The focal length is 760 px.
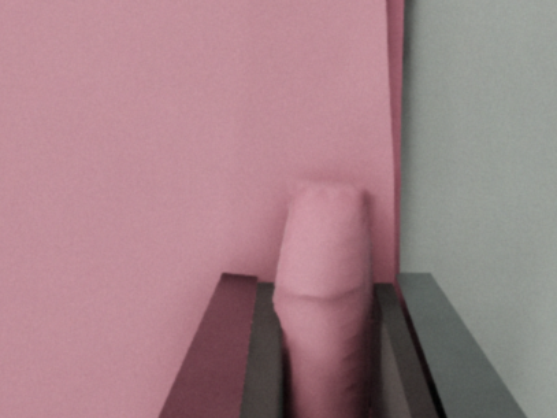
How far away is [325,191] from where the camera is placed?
0.08m

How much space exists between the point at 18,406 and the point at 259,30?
0.06 meters

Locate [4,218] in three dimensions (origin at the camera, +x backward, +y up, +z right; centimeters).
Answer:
(-9.3, -0.1, -3.3)

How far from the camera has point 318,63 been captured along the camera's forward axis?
0.08 meters

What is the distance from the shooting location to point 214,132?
3.24 inches

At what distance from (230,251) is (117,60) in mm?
24

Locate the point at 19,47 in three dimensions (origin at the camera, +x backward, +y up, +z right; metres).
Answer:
(-0.086, 0.018, -0.029)

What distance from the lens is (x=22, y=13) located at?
0.279 feet

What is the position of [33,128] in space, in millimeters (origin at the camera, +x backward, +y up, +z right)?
(-89, 9, -28)

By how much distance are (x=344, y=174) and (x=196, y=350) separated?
2.4 centimetres

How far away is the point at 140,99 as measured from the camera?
0.275 ft

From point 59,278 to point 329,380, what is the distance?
3.9cm

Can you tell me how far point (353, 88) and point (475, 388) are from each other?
0.03m

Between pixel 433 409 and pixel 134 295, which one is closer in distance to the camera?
pixel 433 409

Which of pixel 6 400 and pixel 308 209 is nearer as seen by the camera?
pixel 308 209

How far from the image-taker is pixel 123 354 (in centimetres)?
9.4

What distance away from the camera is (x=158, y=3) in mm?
81

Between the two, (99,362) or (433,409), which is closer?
(433,409)

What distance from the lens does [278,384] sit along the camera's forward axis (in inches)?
2.48

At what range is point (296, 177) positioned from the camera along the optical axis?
81mm

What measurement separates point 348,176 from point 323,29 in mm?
15
